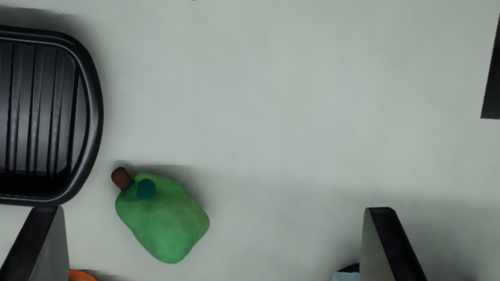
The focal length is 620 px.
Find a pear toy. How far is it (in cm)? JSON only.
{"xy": [179, 214], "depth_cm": 52.2}
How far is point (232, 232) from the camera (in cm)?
58.9
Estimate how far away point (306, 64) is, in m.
0.554
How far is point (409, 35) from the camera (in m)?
0.557
